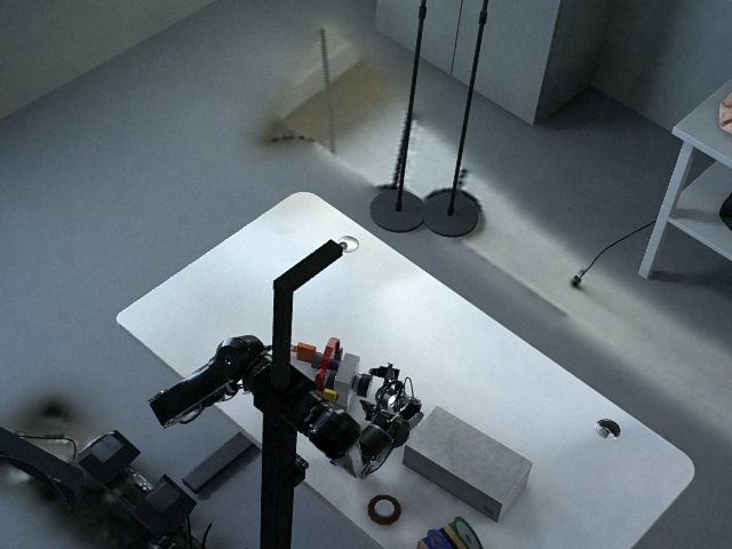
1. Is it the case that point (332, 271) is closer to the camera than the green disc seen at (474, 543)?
no
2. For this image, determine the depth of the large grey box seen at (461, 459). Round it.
From where the picture was taken, the large grey box seen at (461, 459) is about 3.2 m away.
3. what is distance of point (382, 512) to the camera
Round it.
Measured from the camera, point (382, 512) is 3.1 m away.
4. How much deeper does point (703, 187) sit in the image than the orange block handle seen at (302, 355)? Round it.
From the viewpoint, point (703, 187) is farther than the orange block handle seen at (302, 355) by approximately 1.3 m.
